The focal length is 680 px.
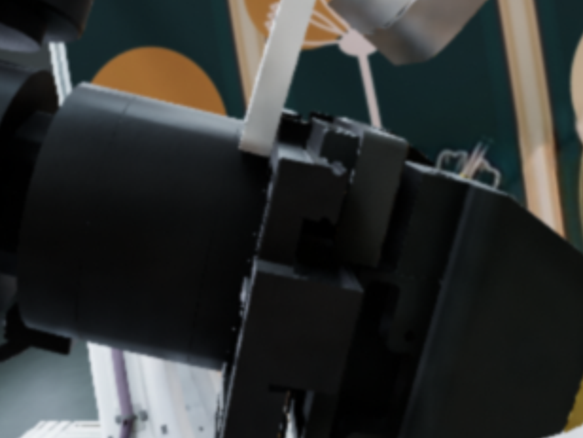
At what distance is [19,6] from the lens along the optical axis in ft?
0.46

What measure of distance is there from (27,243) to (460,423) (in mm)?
92

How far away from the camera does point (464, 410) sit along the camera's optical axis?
0.13 m

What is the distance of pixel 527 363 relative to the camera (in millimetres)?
127

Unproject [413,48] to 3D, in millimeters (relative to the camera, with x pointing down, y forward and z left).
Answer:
(-33, 127, -23)

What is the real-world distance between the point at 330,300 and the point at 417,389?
35 mm

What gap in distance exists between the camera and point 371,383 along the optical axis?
13.8 cm

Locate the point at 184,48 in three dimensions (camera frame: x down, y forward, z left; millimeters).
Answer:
(-234, 923, 154)

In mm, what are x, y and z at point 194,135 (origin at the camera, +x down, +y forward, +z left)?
(-17, 137, 20)

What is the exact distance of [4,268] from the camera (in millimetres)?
146

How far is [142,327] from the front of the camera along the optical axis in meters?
0.13

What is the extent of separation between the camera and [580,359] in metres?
0.13

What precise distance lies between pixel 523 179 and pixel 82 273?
0.78 meters

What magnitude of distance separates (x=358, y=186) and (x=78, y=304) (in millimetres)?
61

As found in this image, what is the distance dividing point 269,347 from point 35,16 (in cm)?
9.5

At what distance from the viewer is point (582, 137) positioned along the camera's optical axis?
31.09 inches

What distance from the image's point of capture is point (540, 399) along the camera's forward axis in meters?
0.13
